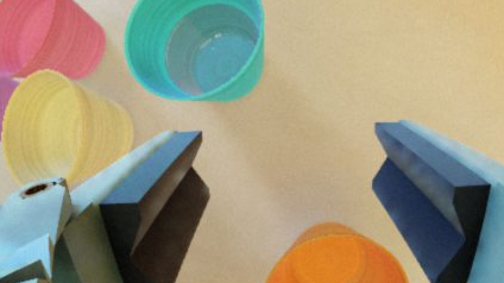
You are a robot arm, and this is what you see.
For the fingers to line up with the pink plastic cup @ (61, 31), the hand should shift fifteen centimetres to the left.
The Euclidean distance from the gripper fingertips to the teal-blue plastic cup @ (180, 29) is fifteen centimetres.
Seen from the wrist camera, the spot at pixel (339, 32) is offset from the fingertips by four centimetres to the right.
